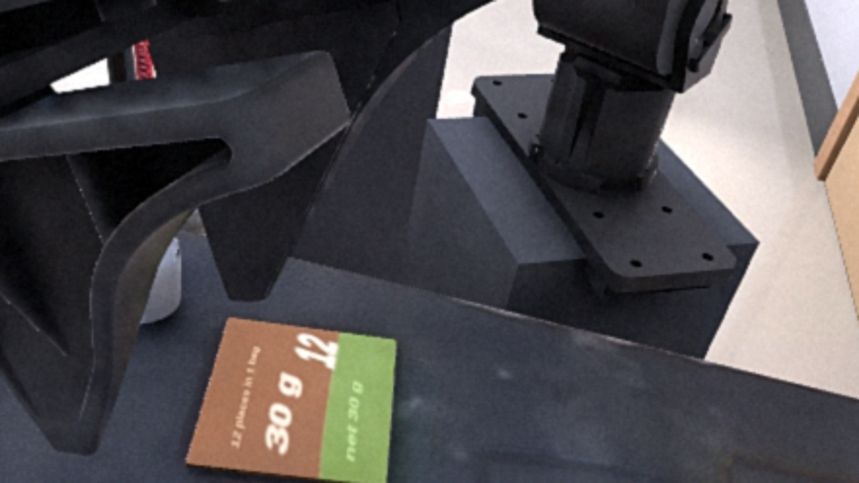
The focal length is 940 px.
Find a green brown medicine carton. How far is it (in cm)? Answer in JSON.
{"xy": [295, 398], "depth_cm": 36.5}
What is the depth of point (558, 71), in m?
0.48
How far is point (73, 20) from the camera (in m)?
0.16
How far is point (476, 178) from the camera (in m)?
0.52
